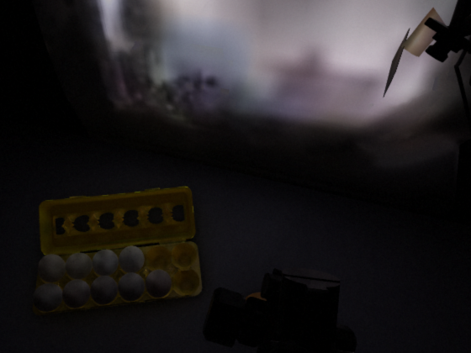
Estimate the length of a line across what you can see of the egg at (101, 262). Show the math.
Real span ≈ 4.2 cm
Endpoints: (91, 262), (118, 262)
Apparent span = 118 - 91 = 27 px
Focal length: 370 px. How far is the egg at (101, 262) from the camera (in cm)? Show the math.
Depth = focal length · real span / apparent span = 370 · 4.2 / 27 = 57.6 cm
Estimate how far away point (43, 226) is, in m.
0.644
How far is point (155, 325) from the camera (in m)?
0.586
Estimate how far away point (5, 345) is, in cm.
57.1
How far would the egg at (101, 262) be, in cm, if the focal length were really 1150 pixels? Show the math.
Depth = focal length · real span / apparent span = 1150 · 4.2 / 27 = 178.9 cm
